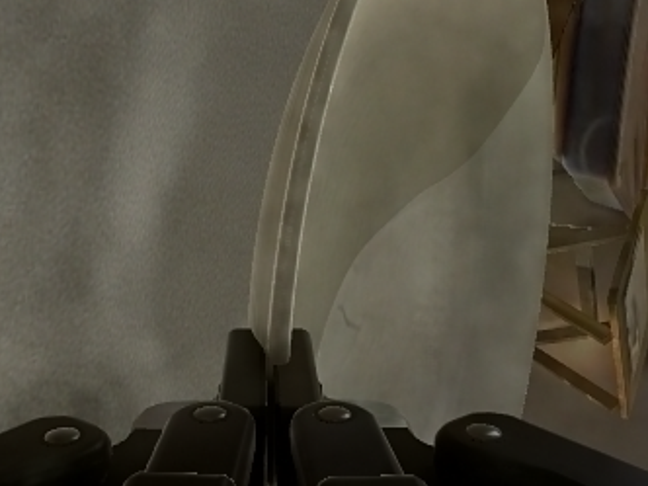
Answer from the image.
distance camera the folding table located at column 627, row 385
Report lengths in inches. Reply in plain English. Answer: Its depth is about 73.2 inches.
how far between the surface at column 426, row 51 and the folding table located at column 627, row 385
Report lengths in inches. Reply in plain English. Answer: approx 70.2 inches
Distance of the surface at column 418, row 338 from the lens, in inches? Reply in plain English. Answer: Estimated at 10.4 inches.
